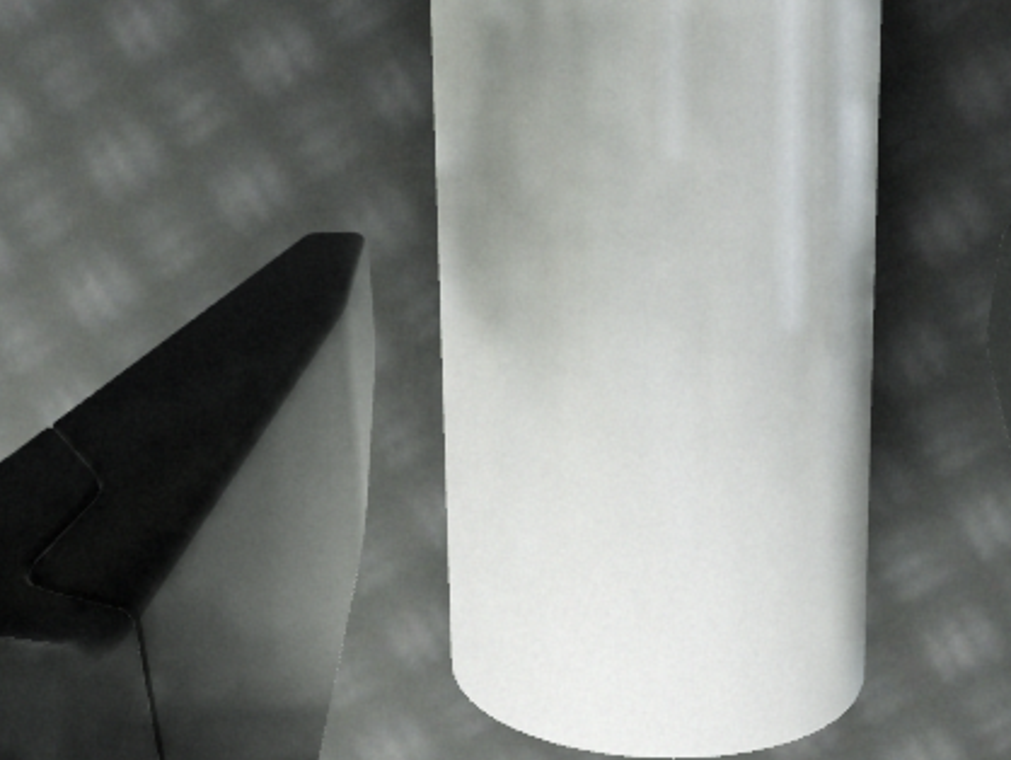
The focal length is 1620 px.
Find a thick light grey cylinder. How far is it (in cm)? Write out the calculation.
Pixel: (661, 376)
Opposite edges: (440, 327), (873, 327)
Size in the image = 873 − 440 = 433 px
Actual size ≈ 3.1 cm
Depth = focal length × actual size / size in the image = 1620 × 3.1 / 433 = 11.6 cm
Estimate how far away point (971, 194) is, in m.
0.136
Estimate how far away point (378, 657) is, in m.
0.149
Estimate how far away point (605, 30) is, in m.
0.104
